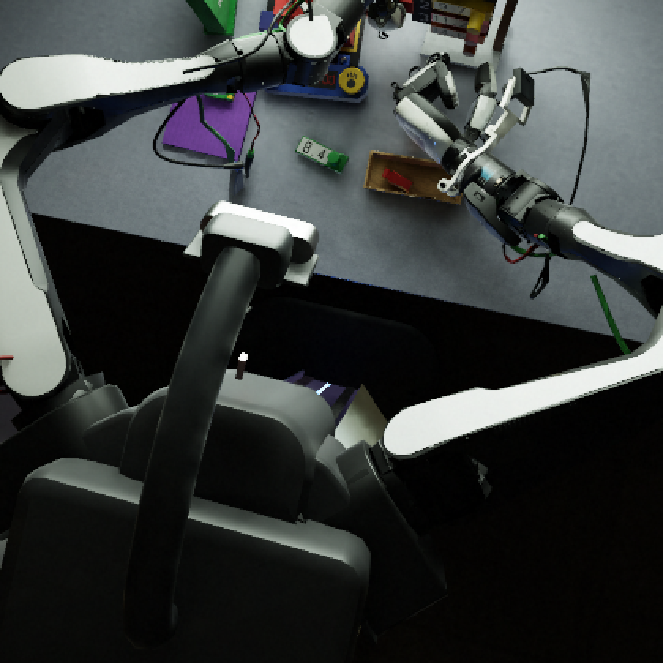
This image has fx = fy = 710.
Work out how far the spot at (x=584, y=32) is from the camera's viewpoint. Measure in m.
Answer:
Approximately 0.986m.
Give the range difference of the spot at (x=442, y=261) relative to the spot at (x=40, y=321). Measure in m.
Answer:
The spot at (x=442, y=261) is farther by 0.400m.
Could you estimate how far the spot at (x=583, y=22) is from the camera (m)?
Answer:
0.986m, roughly.
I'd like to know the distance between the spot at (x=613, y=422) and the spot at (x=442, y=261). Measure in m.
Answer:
About 0.494m apart.
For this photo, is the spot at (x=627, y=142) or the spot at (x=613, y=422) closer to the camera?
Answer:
The spot at (x=613, y=422) is in front.
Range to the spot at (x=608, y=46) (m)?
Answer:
Estimated at 0.984m.
